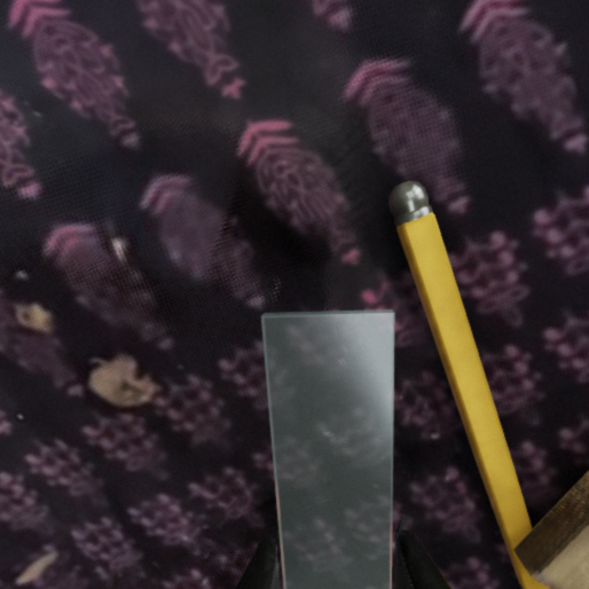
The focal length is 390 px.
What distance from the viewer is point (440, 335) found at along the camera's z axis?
0.101 metres

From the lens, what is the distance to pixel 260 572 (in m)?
0.074

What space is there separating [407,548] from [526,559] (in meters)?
0.055

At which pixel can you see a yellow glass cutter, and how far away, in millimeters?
(466, 371), 102 millimeters

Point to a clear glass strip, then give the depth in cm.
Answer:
(322, 441), 8.1 cm

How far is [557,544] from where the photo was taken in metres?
0.096

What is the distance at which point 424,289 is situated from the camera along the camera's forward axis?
100mm

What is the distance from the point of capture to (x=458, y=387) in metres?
0.102

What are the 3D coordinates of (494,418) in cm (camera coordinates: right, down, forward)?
(5.7, 3.6, 10.2)

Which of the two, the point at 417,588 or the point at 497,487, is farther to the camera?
the point at 497,487

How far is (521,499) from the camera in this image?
10.5 centimetres

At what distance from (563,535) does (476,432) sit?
0.120 feet

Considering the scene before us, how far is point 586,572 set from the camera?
95mm

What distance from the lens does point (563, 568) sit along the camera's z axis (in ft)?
0.313

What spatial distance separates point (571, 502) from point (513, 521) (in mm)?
17

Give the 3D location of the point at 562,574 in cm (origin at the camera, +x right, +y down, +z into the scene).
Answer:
(7.5, 7.9, 9.6)
